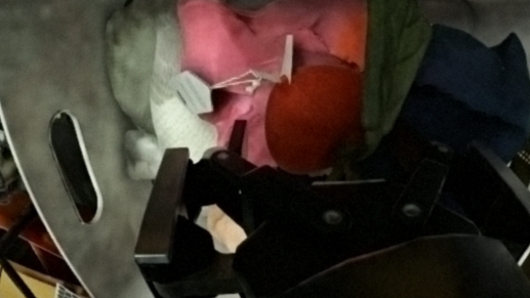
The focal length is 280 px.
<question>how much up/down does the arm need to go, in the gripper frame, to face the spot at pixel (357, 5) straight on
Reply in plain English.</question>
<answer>0.073 metres up in the tool frame.</answer>
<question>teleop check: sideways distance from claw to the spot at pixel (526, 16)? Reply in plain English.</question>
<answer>0.183 metres to the right, roughly.</answer>
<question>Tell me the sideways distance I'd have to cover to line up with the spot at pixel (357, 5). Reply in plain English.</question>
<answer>0.027 metres to the right to line up with the spot at pixel (357, 5).</answer>
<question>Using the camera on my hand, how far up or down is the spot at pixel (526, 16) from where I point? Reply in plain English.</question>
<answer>Jog 0.087 metres up.</answer>
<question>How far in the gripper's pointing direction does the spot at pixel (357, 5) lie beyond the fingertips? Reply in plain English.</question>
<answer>That'd be 0.028 metres.</answer>
